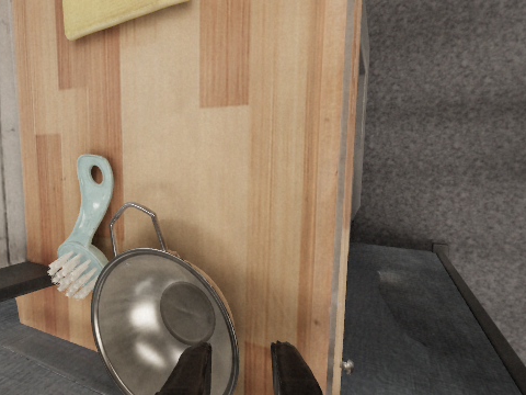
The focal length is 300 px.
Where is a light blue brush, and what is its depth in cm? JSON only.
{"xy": [93, 206], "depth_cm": 21.3}
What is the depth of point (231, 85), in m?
0.17
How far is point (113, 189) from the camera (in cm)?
20.9
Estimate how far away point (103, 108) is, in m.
0.21
